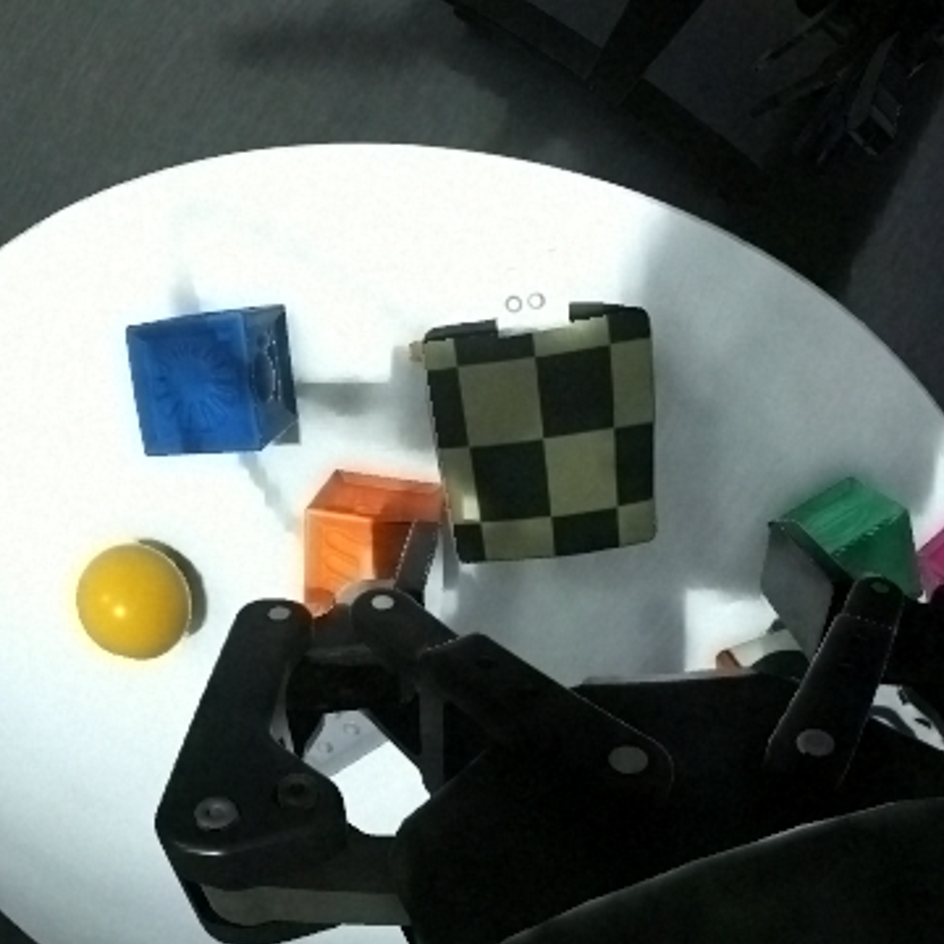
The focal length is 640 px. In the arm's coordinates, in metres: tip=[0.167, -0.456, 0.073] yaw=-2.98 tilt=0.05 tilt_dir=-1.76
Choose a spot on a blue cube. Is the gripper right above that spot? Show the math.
Blue cube: at (224, 389)
Where the gripper would land: (581, 487)
Error right in the picture ≈ -0.134 m
Error up in the picture ≈ 0.025 m
Picture right, in the arm's axes = (cos(yaw), sin(yaw)) = (cos(-2.98), sin(-2.98)) = (-0.987, -0.161)
Picture up, in the arm's axes = (-sin(yaw), cos(yaw)) = (0.161, -0.987)
Move = error right × picture right + error up × picture up = -0.134 × (-0.987, -0.161) + 0.025 × (0.161, -0.987) = (0.136, -0.003) m
New position = tip + move = (0.167, -0.456) + (0.136, -0.003) = (0.303, -0.459) m
Length of the move = √(0.136² + (-0.003)²) = 0.136 m
Lined up (within 0.02 m)? 0.136 ≥ 0.02, so no
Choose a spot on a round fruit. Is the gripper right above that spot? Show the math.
Round fruit: at (129, 614)
Where the gripper would land: (581, 487)
Error right in the picture ≈ -0.194 m
Error up in the picture ≈ -0.081 m
Picture right, in the arm's axes = (cos(yaw), sin(yaw)) = (cos(-2.98), sin(-2.98)) = (-0.987, -0.161)
Picture up, in the arm's axes = (-sin(yaw), cos(yaw)) = (0.161, -0.987)
Move = error right × picture right + error up × picture up = -0.194 × (-0.987, -0.161) + (-0.081) × (0.161, -0.987) = (0.178, 0.111) m
New position = tip + move = (0.167, -0.456) + (0.178, 0.111) = (0.345, -0.345) m
Length of the move = √(0.178² + 0.111²) = 0.210 m
Lined up (within 0.02 m)? 0.210 ≥ 0.02, so no
